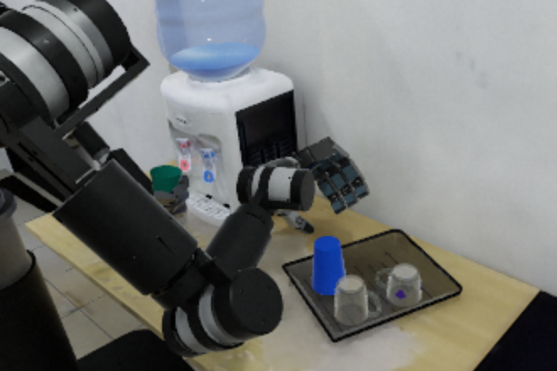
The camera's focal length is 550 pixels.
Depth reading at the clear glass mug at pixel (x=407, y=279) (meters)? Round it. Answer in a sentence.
From the viewpoint of this photo, the clear glass mug at pixel (x=407, y=279) is 1.12m away.
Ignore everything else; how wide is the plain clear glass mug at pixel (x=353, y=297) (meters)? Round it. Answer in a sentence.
The real-world width of the plain clear glass mug at pixel (x=353, y=297) is close to 0.09m.
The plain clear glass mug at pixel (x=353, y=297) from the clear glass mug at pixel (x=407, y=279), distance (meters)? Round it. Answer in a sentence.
The plain clear glass mug at pixel (x=353, y=297) and the clear glass mug at pixel (x=407, y=279) are 0.13m apart.
